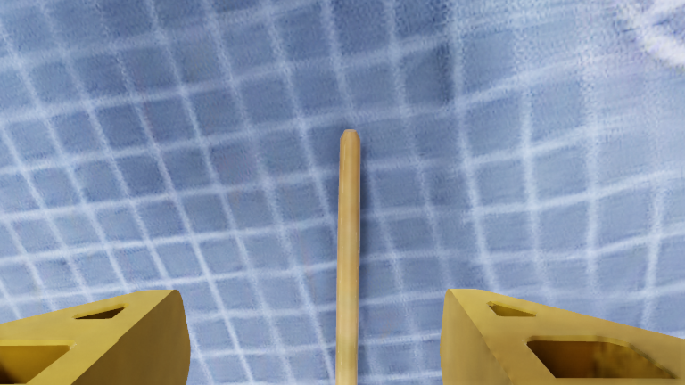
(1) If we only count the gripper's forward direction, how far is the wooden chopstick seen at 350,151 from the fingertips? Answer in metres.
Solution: About 0.051 metres.
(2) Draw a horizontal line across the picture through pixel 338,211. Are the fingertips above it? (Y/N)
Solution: N.
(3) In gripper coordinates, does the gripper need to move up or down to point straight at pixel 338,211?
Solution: Shift down.
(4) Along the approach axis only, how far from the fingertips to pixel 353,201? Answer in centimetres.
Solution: Something like 5.0 centimetres.
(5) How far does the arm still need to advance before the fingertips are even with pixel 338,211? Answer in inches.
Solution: Roughly 2.0 inches.
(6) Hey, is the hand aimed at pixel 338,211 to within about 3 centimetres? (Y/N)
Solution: Y
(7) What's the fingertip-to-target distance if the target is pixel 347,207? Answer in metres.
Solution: roughly 0.050 metres
